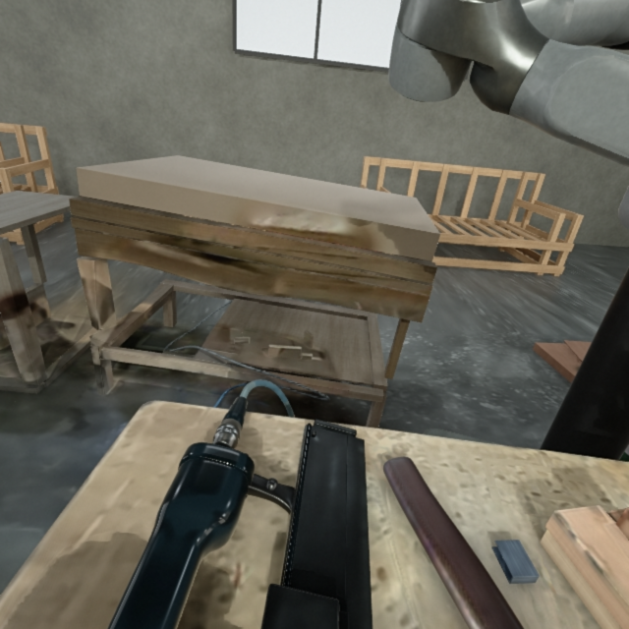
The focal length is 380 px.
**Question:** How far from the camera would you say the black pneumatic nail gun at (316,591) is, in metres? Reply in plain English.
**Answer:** It's 0.291 metres away.

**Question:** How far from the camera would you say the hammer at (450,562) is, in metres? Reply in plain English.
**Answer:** It's 0.326 metres away.

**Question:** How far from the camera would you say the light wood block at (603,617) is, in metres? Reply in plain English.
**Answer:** It's 0.307 metres away.

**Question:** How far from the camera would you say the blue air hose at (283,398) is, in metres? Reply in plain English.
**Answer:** It's 0.596 metres away.

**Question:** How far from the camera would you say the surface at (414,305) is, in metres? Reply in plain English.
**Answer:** It's 1.183 metres away.

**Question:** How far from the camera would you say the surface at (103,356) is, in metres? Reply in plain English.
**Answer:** It's 1.434 metres away.

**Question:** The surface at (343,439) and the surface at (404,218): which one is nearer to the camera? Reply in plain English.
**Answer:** The closer one is the surface at (343,439).

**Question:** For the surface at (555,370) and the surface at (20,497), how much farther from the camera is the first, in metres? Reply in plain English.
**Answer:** Looks like 0.964 metres.

